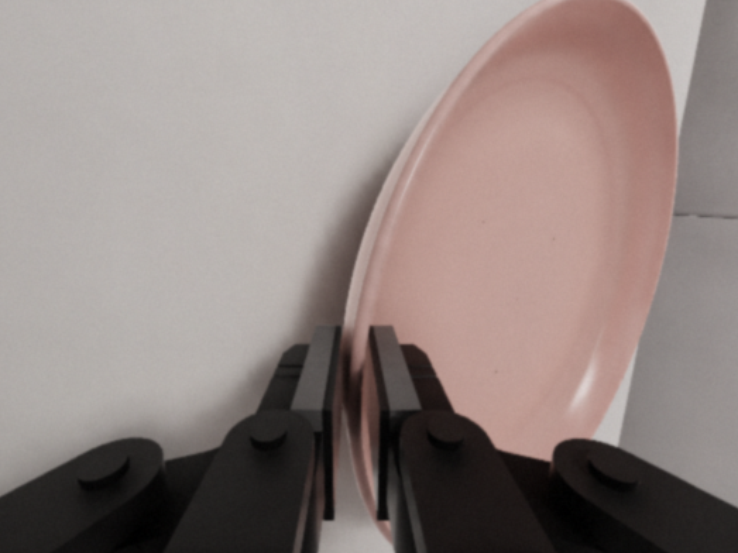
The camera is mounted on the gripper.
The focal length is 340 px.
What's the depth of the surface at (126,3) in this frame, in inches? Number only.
2.8
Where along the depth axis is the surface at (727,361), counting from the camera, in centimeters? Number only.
32.0
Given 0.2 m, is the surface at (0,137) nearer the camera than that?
yep
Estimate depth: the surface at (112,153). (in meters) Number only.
0.075
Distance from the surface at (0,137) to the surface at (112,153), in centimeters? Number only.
1.8
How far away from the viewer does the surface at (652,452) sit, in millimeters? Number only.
391
